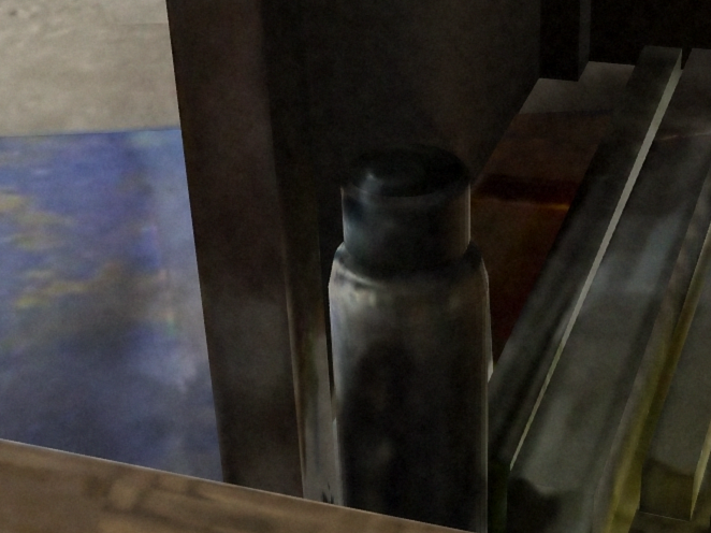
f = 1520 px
**Is the surface at column 411, row 274 farther from the camera than the surface at column 603, row 157?**
No.

**Give me the depth of the dark water bottle @ column 436, row 351. [inches] Reply in plain English.**
Maybe 26.4 inches.

**I'd like the distance from the camera to the grey strip @ column 609, row 327. [inches] Reply in plain English.**
Looks like 34.6 inches.

